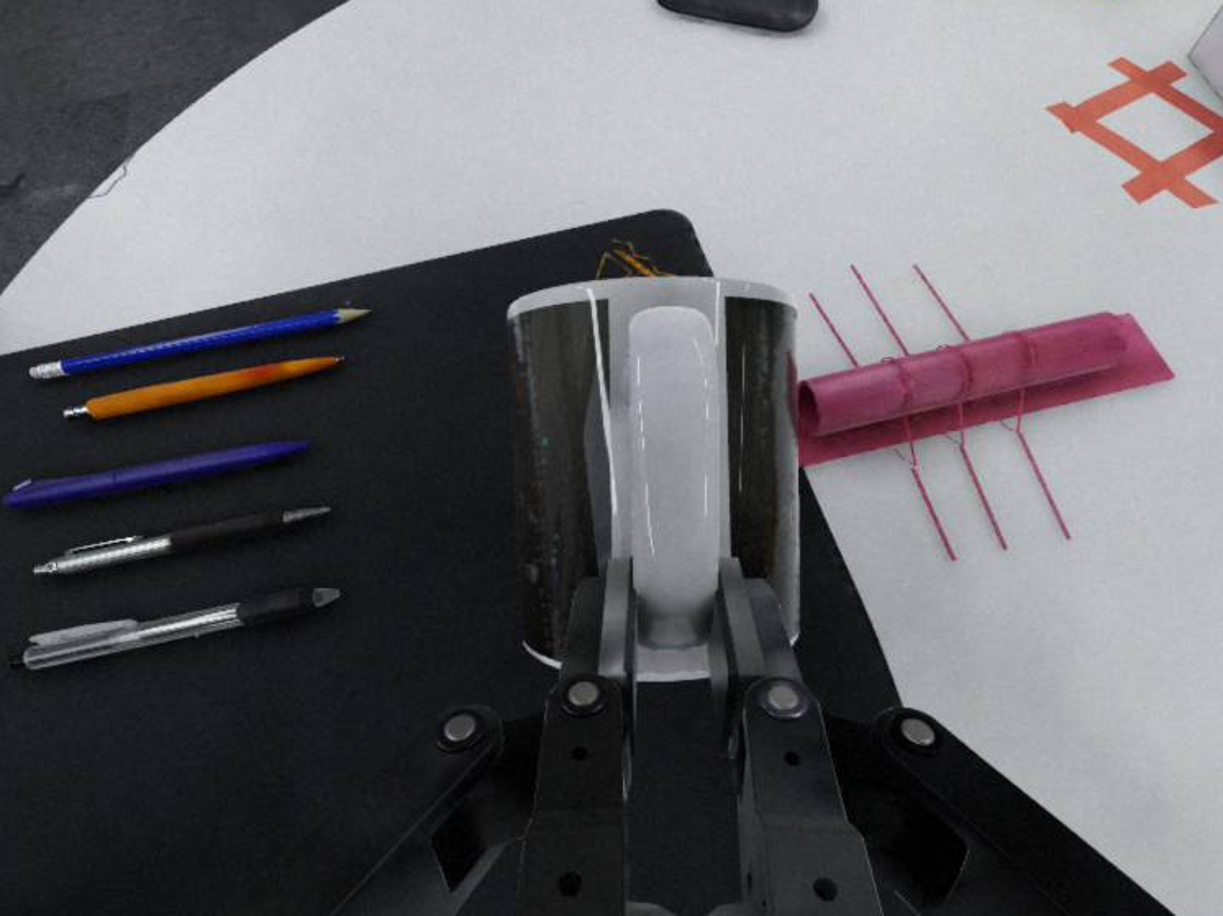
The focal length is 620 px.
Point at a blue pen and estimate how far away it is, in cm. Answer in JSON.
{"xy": [194, 469], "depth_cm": 29.3}
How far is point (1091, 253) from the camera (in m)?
0.345
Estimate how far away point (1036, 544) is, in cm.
27.4
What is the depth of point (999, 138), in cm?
38.8
